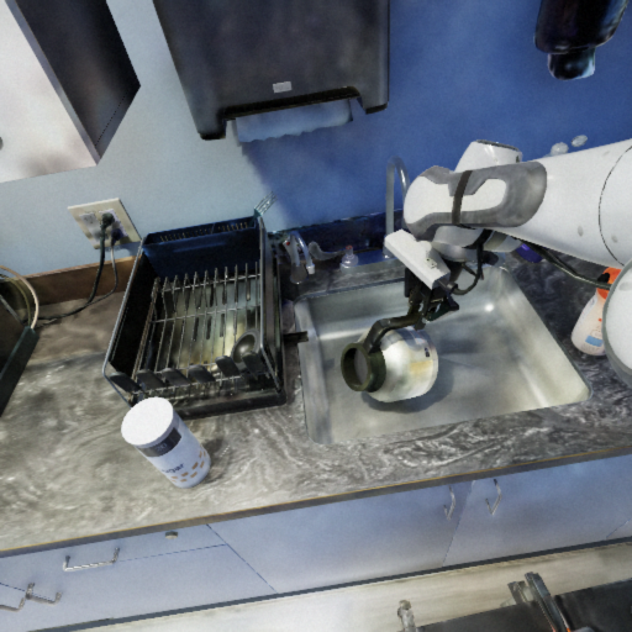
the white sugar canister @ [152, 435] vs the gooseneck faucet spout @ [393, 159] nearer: the white sugar canister
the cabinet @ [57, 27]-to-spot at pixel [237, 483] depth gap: 20.0 centimetres
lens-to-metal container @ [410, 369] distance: 78.7 centimetres
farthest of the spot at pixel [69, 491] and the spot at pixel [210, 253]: the spot at pixel [210, 253]
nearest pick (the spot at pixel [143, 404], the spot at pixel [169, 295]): the spot at pixel [143, 404]
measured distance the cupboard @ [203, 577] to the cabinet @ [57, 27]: 109.6 centimetres
